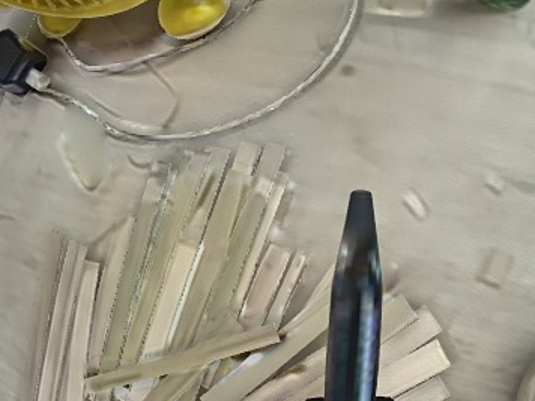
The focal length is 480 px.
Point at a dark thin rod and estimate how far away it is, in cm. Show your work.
Pixel: (343, 362)
Edges: (327, 341), (380, 345)
Span in pixels = √((380 - 327)² + (345 - 341)²) = 53 px
Physical span ≈ 1.1 cm
Depth = focal length · physical span / span in pixels = 480 · 1.1 / 53 = 10.0 cm
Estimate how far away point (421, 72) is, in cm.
26.1
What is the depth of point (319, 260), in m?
0.26
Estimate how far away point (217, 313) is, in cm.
27.1
